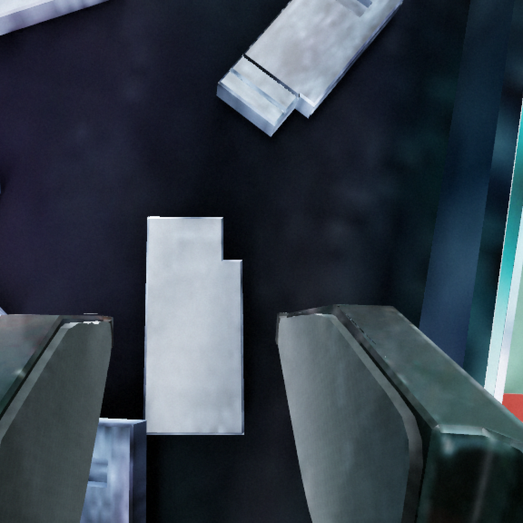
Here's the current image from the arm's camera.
Would you mind estimating how wide the light grey notched block at pixel x=200, y=351 is? Use millimetres. Answer: 19
Length of the light grey notched block at pixel x=200, y=351 (longest side)? Use millimetres. Answer: 41
Could you estimate how far the light grey notched block at pixel x=200, y=351 is from the camera? Use millimetres. Answer: 95
